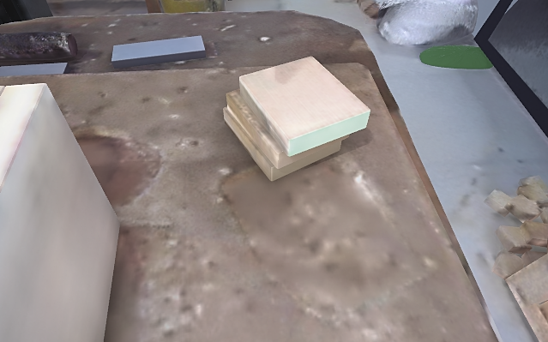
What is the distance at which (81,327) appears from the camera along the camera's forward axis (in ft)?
0.611

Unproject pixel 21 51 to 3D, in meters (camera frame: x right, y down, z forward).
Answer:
(-0.290, -0.137, 0.426)

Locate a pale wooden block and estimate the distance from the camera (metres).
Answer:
[282,97], 0.283 metres

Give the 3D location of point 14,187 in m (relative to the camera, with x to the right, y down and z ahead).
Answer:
(-0.100, 0.006, 0.143)

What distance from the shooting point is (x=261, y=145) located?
28.7 centimetres

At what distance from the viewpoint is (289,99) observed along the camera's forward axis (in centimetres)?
28.2

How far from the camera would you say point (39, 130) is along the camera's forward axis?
166 millimetres

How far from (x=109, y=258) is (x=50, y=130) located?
9.6 centimetres

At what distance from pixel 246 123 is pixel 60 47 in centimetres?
28.0

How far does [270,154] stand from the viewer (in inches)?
11.01

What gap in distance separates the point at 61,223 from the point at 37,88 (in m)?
0.064

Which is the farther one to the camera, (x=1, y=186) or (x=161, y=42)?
(x=161, y=42)

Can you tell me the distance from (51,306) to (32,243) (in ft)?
0.100

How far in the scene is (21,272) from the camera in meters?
0.141

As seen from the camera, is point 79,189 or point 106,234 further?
point 106,234

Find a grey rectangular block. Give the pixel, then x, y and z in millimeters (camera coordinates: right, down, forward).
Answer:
(187, 50), at (-104, -145, 446)

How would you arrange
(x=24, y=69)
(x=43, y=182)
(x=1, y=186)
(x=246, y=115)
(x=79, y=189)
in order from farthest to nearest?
(x=24, y=69), (x=246, y=115), (x=79, y=189), (x=43, y=182), (x=1, y=186)

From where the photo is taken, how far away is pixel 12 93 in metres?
0.172

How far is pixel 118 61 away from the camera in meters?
0.431
